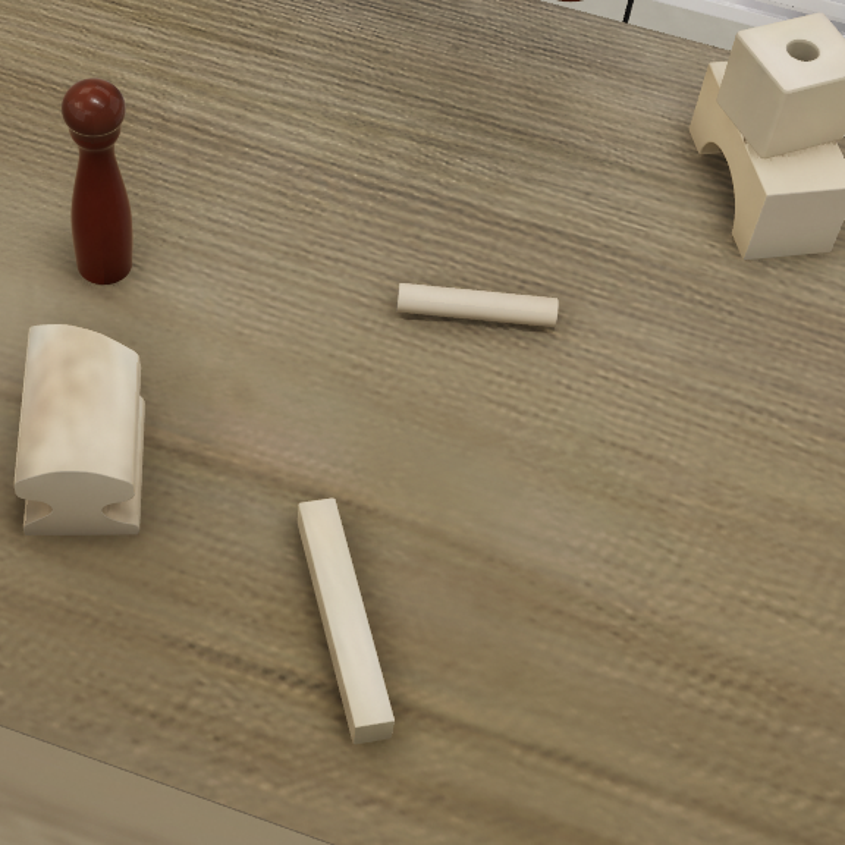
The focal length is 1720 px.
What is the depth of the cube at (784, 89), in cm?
52.9
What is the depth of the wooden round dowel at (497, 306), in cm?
51.3
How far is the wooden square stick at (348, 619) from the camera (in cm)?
46.9
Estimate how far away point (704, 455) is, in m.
0.496
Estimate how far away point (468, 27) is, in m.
0.606
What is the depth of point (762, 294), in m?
0.535
